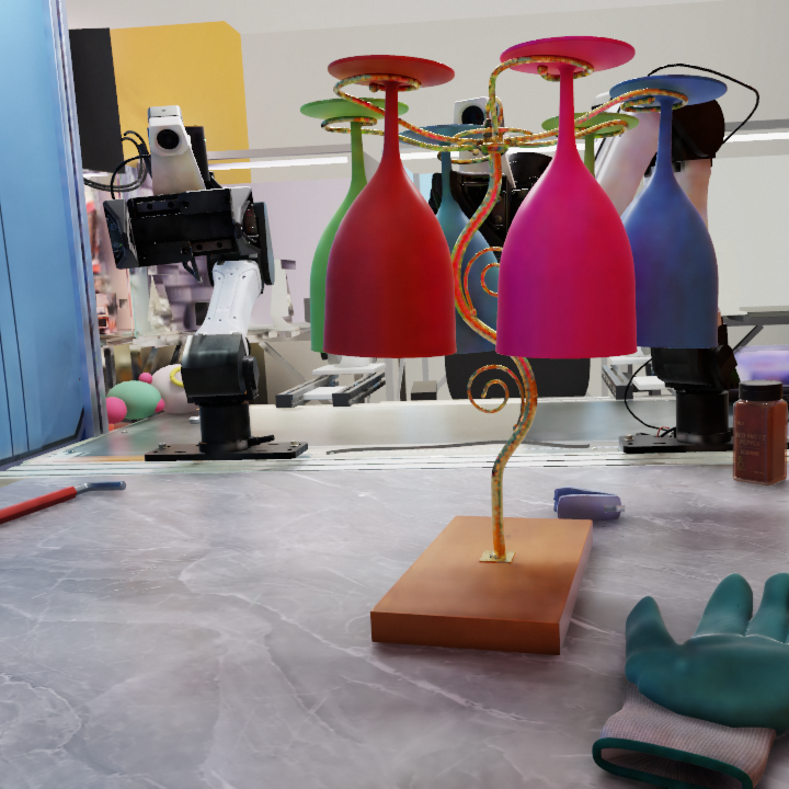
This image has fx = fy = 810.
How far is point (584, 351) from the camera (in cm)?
43.6
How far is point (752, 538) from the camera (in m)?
0.68
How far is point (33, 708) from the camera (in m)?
0.44
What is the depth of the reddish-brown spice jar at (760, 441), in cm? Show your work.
Real size ≈ 8.9 cm
Endpoints: (760, 401), (760, 485)
Size in pixels = 485 - 401 = 84 px
Depth = focal length × real size / size in pixels = 810 × 8.9 / 84 = 85.8 cm
